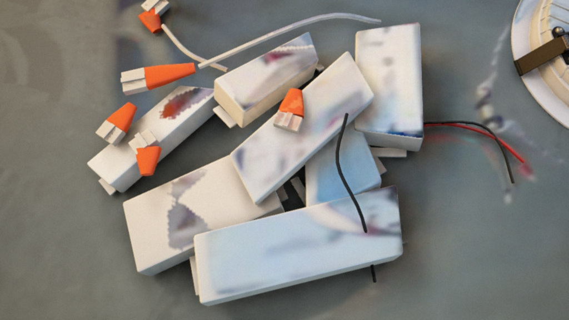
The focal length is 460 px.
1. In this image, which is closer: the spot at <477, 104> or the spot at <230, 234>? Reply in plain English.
The spot at <230, 234> is nearer the lens.
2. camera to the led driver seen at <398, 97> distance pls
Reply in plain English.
Around 319 millimetres.
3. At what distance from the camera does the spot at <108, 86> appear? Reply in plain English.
The camera is 387 millimetres from the spot at <108, 86>.
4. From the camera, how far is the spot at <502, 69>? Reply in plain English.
I'd say 348 millimetres.
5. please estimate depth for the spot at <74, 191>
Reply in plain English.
357 millimetres or so.
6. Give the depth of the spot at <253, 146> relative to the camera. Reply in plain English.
Looks like 304 millimetres.
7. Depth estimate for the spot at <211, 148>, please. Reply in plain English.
Maybe 355 millimetres.
